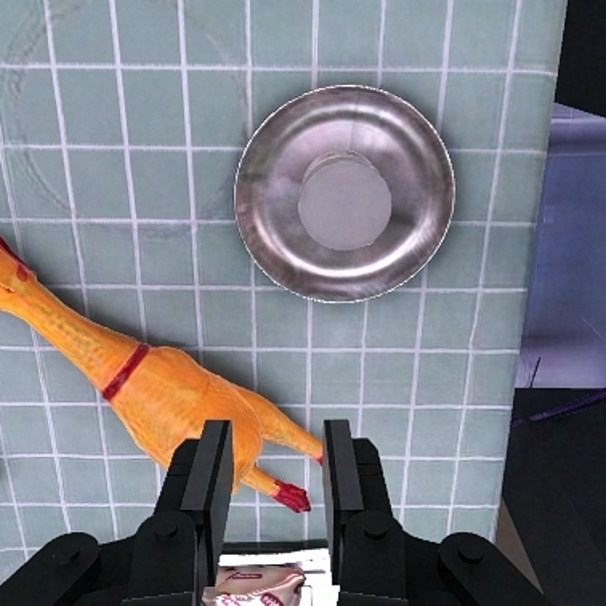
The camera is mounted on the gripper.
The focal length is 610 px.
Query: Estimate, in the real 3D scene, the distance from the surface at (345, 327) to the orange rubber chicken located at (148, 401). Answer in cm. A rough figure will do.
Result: 14
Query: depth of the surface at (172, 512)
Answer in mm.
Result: 132
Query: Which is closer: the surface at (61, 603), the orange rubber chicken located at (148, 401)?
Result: surface at (61, 603)
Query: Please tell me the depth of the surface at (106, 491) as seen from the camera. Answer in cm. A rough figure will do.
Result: 49
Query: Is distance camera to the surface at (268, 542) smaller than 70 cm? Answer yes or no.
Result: Yes
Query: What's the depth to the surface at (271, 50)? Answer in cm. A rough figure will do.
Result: 35
